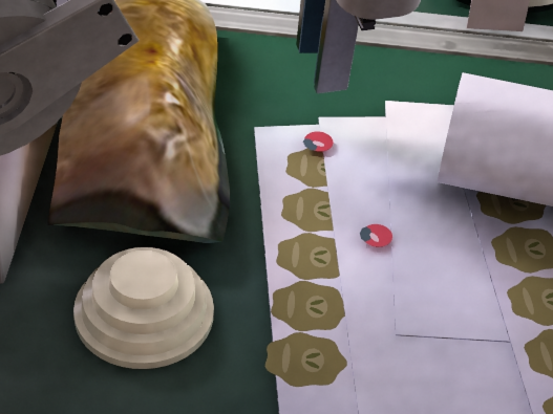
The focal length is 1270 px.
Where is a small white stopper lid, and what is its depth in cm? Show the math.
Pixel: (141, 302)
Edge pixels: (98, 356), (189, 266)
Size in pixels = √((189 − 98)² + (356 − 266)²) = 128 px
Real size ≈ 6.7 cm
Distance = focal length × real size / size in pixels = 1270 × 6.7 / 128 = 66.5 cm
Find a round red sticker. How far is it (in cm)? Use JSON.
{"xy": [320, 143], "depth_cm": 77.7}
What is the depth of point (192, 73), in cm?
76.4
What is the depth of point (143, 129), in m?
0.699
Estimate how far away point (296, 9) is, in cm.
87.5
